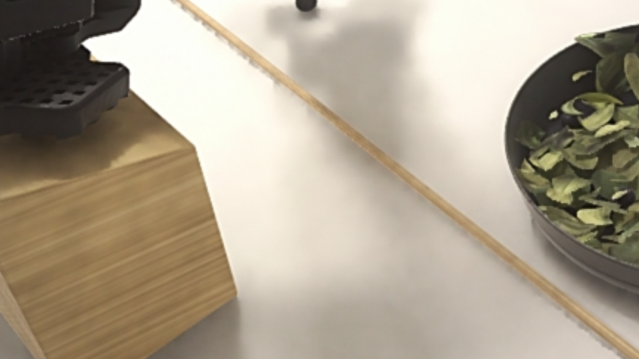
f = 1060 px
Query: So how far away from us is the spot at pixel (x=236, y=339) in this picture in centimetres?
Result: about 59.9cm
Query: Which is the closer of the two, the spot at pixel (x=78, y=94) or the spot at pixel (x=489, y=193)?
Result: the spot at pixel (x=78, y=94)
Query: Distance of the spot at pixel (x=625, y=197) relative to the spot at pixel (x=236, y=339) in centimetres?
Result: about 23.9cm
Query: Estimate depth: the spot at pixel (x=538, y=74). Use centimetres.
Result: about 67.2cm
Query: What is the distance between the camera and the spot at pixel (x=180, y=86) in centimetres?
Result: about 76.4cm
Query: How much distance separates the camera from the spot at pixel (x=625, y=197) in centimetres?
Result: about 62.0cm
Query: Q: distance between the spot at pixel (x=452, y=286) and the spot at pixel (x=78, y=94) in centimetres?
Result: about 23.9cm
